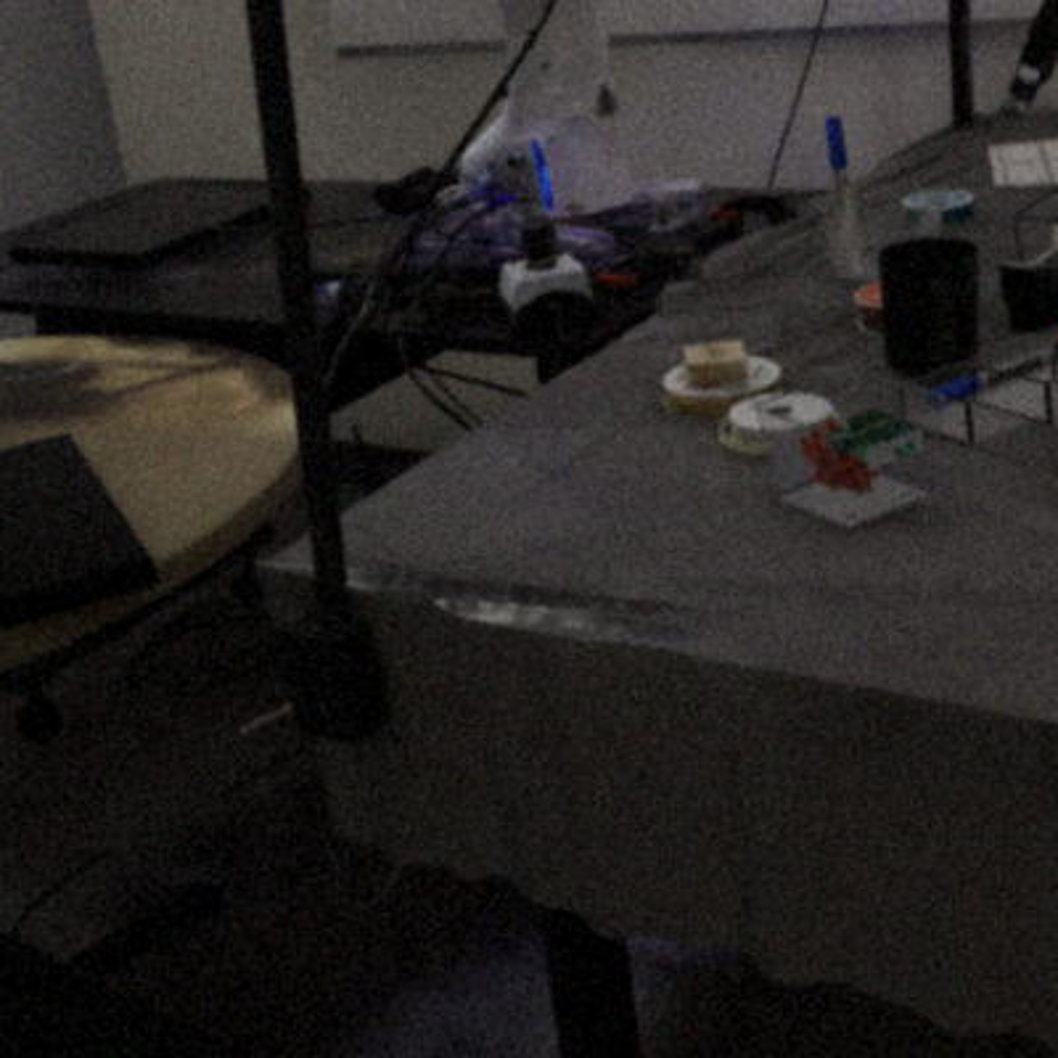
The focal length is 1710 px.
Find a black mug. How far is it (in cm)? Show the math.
Position in the image: (948, 305)
Edge pixels: (881, 308), (977, 308)
Apparent size = 977 − 881 = 96 px
Actual size ≈ 7.8 cm
Distance = focal length × actual size ÷ apparent size = 1710 × 7.8 ÷ 96 = 138.9 cm
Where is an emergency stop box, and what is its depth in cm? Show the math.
Position in the image: (532, 308)
Edge pixels: (500, 279), (580, 264)
Apparent size = √((580 − 500)² + (279 − 264)²) = 81 px
Actual size ≈ 8.3 cm
Distance = focal length × actual size ÷ apparent size = 1710 × 8.3 ÷ 81 = 175.2 cm
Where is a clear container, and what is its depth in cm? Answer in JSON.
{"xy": [1056, 390], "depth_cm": 119.9}
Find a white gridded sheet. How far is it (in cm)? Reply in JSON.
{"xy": [1046, 170], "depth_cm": 202.7}
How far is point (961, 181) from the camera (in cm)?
205.0
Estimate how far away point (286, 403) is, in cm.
167.1
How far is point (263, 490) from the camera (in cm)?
146.9
